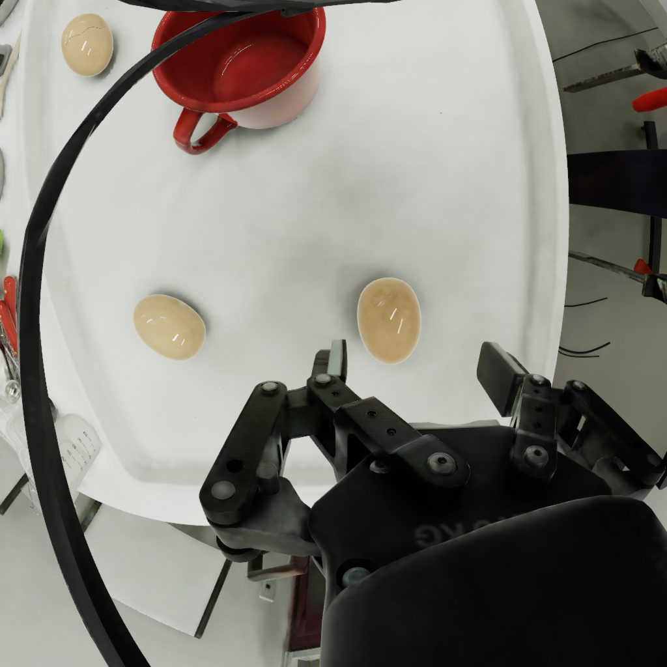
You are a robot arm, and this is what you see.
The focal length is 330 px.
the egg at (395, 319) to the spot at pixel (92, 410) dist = 0.303 meters
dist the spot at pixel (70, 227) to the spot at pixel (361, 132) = 0.263 meters
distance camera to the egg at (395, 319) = 0.206 meters
